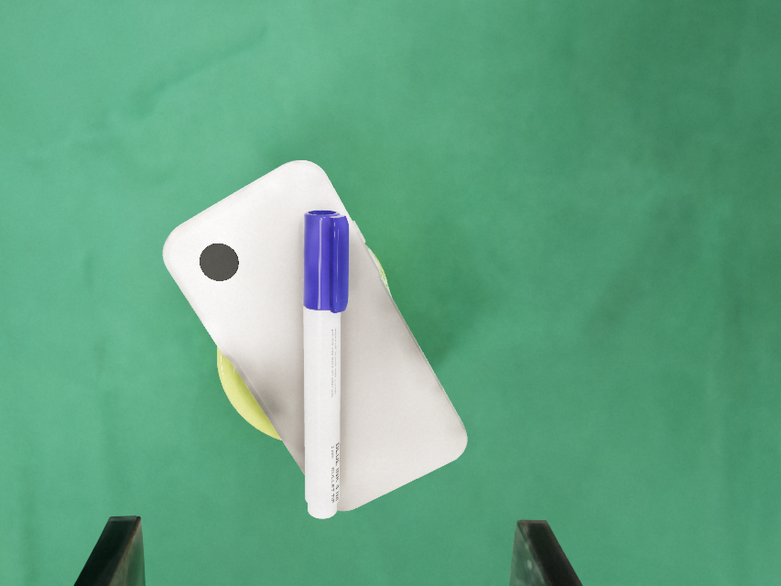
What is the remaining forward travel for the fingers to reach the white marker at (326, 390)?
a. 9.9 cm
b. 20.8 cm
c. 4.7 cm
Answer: a
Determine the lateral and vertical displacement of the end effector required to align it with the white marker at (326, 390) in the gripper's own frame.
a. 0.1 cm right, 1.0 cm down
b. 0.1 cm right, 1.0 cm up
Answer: a
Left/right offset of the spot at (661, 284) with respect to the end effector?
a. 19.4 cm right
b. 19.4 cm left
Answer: a
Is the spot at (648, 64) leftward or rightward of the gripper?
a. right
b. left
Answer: a
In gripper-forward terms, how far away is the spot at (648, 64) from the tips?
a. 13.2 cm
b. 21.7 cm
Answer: b
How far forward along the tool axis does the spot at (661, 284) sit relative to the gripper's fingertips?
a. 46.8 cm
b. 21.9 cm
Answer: b
